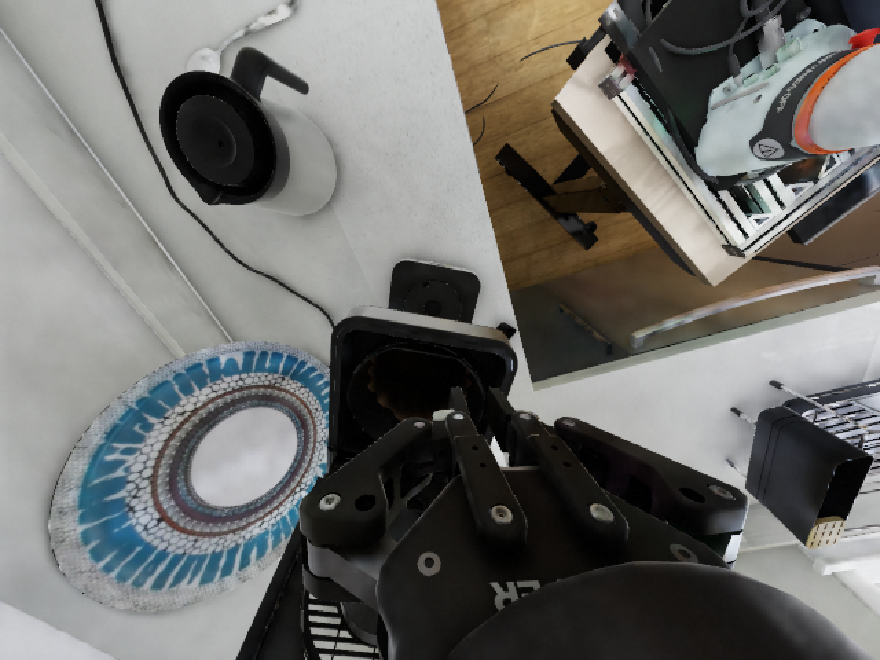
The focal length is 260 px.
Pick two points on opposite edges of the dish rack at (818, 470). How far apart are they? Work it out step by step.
Physical span ~ 32.5 cm
Edges: (802, 394), (802, 543)
Span in pixels = 543 - 394 = 149 px
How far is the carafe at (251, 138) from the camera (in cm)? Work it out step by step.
Physical span ~ 18.3 cm
Edges: (176, 165), (307, 119)
Span in pixels = sqrt((307 - 176)**2 + (165 - 119)**2) = 139 px
Depth = focal length * physical span / span in pixels = 260 * 18.3 / 139 = 34.2 cm
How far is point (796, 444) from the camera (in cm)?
53.6
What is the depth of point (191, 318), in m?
0.546
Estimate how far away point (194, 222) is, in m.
0.512
